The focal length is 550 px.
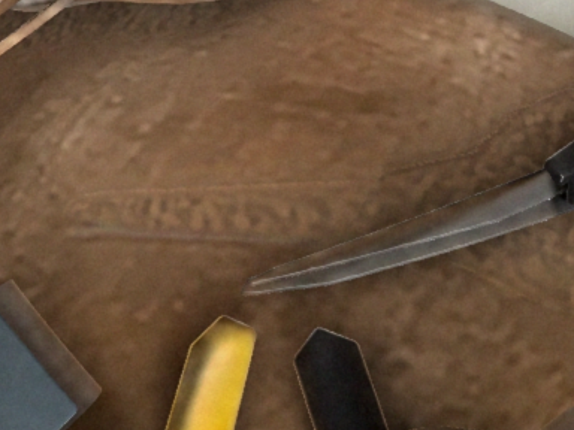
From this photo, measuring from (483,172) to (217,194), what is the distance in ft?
0.212

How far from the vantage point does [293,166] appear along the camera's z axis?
13.1 cm

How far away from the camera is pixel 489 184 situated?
0.127 m

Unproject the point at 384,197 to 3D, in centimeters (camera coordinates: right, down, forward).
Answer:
(2.3, -0.4, 12.7)

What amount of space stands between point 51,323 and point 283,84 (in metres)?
0.084

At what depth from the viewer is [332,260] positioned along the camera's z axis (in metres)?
0.116

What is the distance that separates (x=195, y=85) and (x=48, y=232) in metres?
0.055

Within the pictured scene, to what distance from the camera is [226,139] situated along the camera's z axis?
0.136 metres

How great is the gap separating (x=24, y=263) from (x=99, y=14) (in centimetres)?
8.5

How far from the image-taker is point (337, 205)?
0.126 metres

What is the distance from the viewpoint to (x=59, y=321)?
116mm

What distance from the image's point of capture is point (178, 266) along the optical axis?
121mm

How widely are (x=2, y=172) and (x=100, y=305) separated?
0.167 feet

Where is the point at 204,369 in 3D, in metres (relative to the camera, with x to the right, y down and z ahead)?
(-0.015, 0.029, 0.100)

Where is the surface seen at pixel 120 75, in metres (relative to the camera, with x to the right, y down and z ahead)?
(-0.047, -0.040, 0.148)

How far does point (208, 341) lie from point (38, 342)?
0.034 metres

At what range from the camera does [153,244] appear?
12.4cm

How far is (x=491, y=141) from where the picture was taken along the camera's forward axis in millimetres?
132
